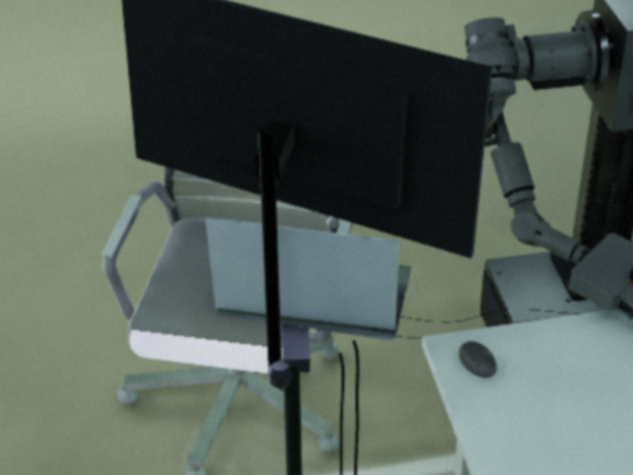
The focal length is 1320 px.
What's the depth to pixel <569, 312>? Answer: 3.30 m.
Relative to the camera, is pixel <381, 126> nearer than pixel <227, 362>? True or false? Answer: True.
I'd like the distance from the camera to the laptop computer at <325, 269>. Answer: 2.38 m.
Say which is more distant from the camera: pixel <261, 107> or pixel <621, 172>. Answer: Pixel <621, 172>.
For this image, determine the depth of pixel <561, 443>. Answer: 2.48 m.
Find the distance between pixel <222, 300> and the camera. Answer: 2.49 m.
